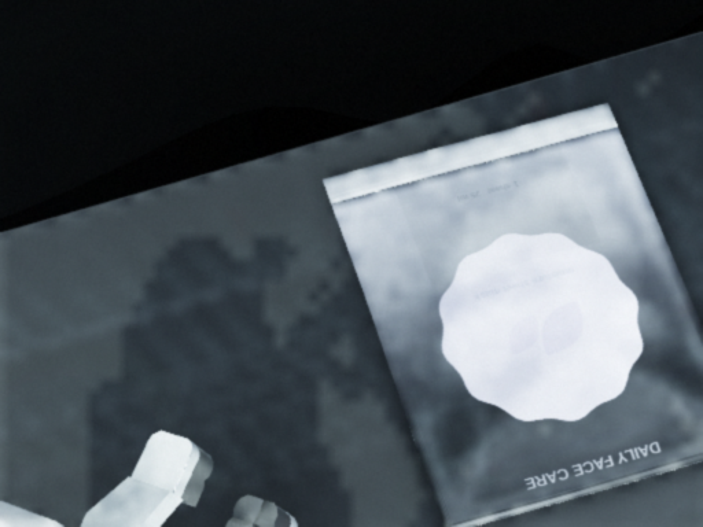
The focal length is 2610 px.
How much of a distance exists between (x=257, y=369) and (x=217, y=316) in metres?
0.030

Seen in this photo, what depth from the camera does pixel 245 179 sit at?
3.728 feet

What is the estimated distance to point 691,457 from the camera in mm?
1082

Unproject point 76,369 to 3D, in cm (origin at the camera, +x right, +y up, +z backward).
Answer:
(-11.6, -4.5, -109.5)

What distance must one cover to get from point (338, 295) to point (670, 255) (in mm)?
144

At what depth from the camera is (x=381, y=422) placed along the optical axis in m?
1.089

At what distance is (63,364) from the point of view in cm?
109.5

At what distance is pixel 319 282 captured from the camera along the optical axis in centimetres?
111.6

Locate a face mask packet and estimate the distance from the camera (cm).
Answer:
(511, 302), 110.7 cm

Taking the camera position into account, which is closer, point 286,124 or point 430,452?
point 430,452

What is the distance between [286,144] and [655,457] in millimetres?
834

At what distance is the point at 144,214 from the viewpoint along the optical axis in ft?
3.698

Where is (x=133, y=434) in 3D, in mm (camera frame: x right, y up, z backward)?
(-90, -71, -1083)

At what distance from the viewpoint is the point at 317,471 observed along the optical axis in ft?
3.539

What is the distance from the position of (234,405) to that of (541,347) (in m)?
0.132

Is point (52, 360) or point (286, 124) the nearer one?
point (52, 360)

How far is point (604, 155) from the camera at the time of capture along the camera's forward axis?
1.142 m
